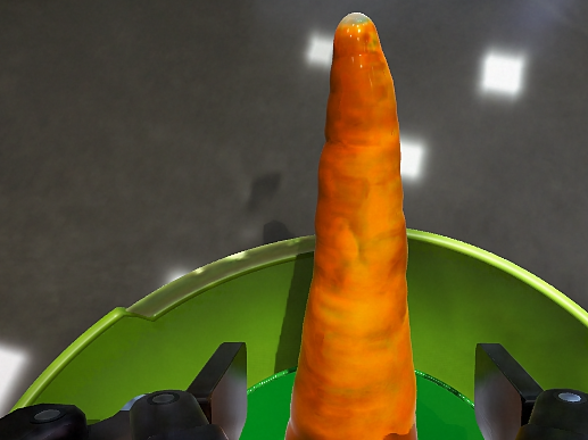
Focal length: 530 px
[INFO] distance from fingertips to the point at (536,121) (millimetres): 193
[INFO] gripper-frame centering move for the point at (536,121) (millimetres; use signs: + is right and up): [+98, +85]
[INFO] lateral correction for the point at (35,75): left
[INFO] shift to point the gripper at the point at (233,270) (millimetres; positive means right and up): [-38, +27]
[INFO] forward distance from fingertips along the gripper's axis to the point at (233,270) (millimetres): 13
